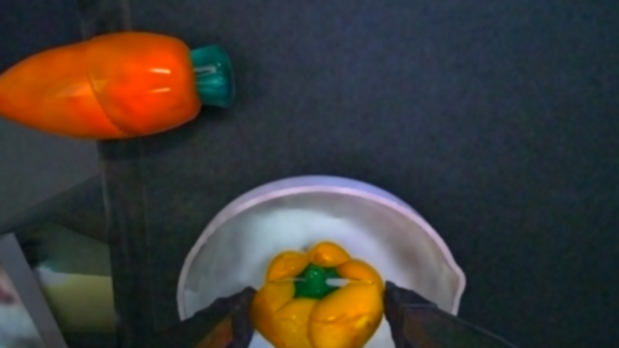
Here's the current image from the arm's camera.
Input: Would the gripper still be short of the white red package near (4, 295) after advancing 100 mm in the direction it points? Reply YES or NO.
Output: YES
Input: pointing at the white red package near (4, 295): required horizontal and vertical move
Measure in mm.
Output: left 321, down 123
